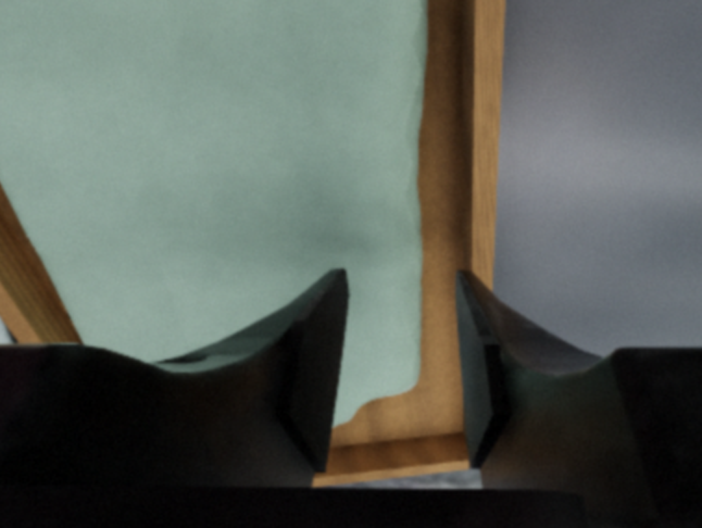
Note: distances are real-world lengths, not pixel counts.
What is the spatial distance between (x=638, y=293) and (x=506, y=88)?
0.396 feet

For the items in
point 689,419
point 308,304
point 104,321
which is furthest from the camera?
point 104,321

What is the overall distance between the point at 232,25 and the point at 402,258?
94 mm

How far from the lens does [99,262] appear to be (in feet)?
0.553

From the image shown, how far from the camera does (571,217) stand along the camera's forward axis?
0.178 m

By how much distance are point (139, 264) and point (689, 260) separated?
8.98 inches

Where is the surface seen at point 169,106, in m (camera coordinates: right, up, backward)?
(-0.053, 0.047, -0.139)

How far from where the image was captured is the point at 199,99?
0.138 meters

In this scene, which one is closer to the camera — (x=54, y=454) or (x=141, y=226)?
(x=54, y=454)

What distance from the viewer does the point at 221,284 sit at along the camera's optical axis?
0.172 m

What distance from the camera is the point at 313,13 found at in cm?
12.5

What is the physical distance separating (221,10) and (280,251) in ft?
0.253

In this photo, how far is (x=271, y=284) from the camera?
17.5cm

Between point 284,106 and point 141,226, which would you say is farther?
point 141,226

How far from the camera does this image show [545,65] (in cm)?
14.6

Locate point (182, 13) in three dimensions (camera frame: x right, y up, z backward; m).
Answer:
(-0.045, 0.068, -0.126)

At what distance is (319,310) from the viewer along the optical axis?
0.377ft
